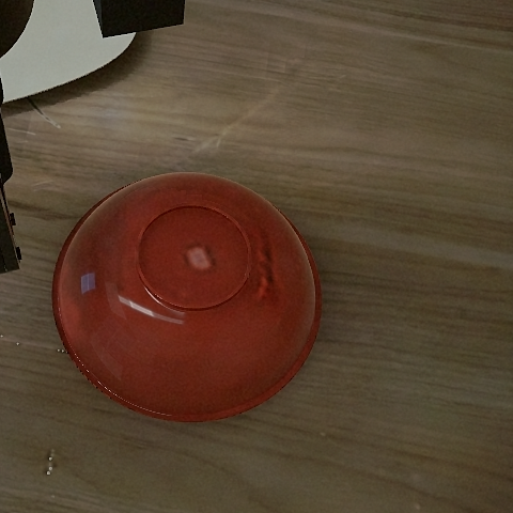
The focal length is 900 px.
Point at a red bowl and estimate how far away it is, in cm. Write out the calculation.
Location: (150, 270)
Endpoints: (51, 297), (321, 297)
Span in the image = 321 - 51 = 270 px
Real span ≈ 16.5 cm
Depth = focal length × real span / span in the image = 900 × 16.5 / 270 = 55.0 cm
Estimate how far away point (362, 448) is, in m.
0.524
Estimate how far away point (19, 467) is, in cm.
50.9
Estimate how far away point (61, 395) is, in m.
0.528
